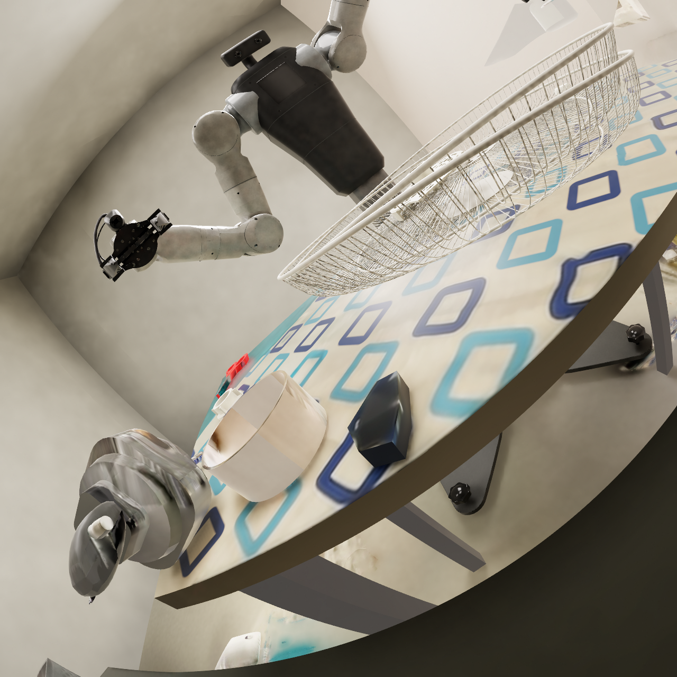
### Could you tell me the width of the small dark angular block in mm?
30 mm.

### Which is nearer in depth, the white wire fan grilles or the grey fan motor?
The white wire fan grilles.

